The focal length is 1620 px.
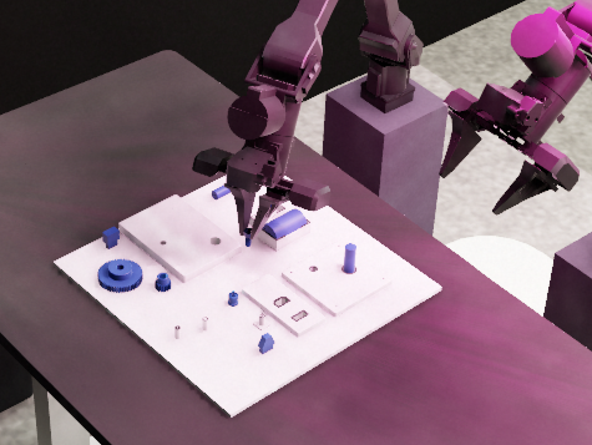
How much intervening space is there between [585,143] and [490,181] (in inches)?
11.40

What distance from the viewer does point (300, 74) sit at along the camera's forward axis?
7.015 feet

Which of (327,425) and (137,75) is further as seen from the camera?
(137,75)

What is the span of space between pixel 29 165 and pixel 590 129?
6.183 ft

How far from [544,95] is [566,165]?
94mm

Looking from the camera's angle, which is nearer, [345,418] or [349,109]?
[345,418]

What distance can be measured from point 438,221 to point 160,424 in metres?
1.708

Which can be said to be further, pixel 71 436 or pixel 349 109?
pixel 71 436

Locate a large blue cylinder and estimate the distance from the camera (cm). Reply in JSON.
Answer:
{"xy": [291, 218], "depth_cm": 229.1}

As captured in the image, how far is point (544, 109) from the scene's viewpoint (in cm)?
191.3

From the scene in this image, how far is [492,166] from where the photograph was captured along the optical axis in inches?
149.88

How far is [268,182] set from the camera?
2.121 metres

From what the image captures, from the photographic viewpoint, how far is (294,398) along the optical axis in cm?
206.9

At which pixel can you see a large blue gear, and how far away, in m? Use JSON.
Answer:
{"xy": [119, 271], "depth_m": 2.206}

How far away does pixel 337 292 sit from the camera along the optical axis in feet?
7.249

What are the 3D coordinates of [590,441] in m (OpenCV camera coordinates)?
(0.369, 0.275, 2.030)

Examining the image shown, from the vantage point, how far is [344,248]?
89.85 inches

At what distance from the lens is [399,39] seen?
8.075 feet

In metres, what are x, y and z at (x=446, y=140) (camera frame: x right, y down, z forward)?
(0.361, -0.197, 3.881)
